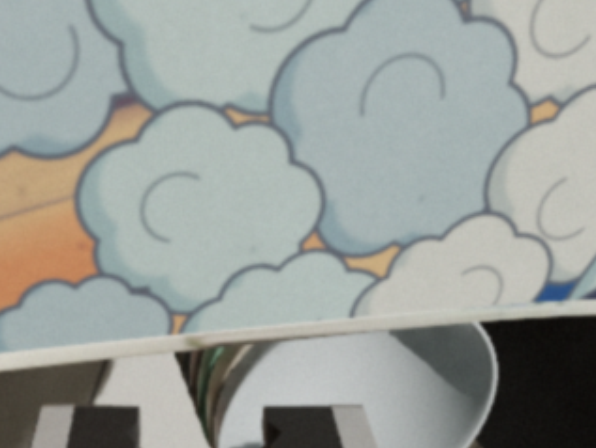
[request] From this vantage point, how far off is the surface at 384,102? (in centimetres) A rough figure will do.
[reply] 12 cm
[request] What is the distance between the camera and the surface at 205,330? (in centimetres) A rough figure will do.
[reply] 13 cm
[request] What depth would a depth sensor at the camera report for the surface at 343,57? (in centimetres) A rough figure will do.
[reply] 12 cm
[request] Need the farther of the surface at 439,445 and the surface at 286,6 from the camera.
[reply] the surface at 439,445
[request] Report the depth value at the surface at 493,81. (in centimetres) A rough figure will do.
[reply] 13 cm
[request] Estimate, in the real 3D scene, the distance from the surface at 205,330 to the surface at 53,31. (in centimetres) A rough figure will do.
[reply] 6 cm
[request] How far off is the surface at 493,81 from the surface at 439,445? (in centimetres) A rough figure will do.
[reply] 12 cm
